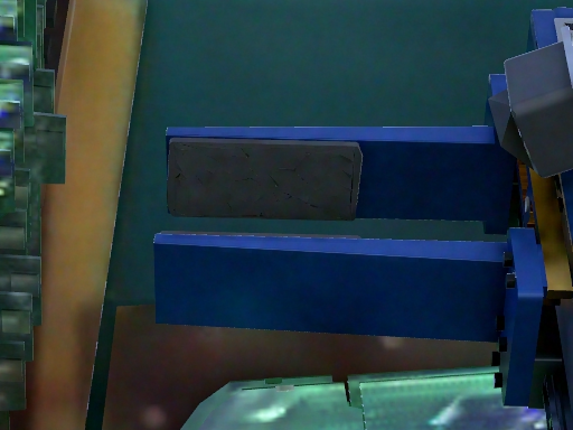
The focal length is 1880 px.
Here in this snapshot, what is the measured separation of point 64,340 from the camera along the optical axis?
0.657 meters

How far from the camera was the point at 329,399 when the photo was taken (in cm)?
64.5

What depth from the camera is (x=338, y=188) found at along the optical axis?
50.7 cm

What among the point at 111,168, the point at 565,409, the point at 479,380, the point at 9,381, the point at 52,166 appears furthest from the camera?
the point at 111,168

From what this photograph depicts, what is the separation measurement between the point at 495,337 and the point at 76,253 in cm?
23.7

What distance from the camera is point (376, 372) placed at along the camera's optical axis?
2.156 feet

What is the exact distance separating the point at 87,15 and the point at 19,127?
0.233 meters

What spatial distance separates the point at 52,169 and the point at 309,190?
11.7 centimetres

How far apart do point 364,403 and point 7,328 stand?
0.477ft

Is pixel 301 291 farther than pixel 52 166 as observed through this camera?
No

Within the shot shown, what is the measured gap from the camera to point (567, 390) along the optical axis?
0.454 meters

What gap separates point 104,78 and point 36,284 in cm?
17.1

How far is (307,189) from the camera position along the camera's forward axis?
507 mm

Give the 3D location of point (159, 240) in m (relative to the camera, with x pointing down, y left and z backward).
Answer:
(0.006, 0.031, -0.464)

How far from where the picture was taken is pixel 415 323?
0.474 meters

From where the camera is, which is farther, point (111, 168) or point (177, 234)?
point (111, 168)

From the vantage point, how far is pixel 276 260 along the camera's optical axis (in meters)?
0.464

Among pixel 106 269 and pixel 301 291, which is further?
pixel 106 269

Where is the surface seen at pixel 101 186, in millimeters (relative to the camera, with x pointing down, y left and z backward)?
(-10, 68, -689)

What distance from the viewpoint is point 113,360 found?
654 mm

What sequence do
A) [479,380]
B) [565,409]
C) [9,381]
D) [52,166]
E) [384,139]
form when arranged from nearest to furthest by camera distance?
[565,409] → [384,139] → [9,381] → [52,166] → [479,380]

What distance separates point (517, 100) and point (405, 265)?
49 millimetres

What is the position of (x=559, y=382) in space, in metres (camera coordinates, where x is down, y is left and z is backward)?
(0.041, -0.066, -0.457)
